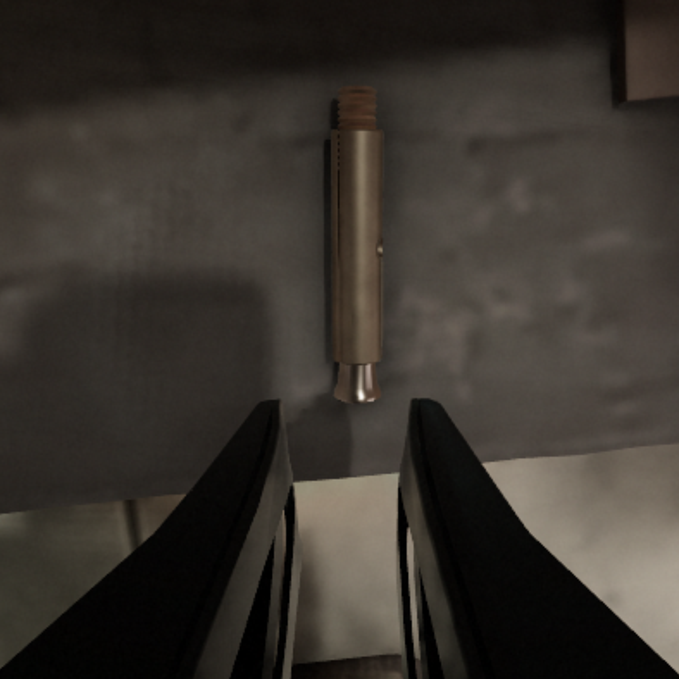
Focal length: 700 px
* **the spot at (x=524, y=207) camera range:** 13.7 cm
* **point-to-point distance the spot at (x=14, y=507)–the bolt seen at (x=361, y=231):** 9.4 cm
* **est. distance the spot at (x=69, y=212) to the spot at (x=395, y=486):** 14.3 cm
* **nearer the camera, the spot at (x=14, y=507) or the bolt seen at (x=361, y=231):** The bolt seen at (x=361, y=231)
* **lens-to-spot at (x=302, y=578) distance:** 24.5 cm
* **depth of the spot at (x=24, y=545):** 24.2 cm
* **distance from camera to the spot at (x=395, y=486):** 23.7 cm
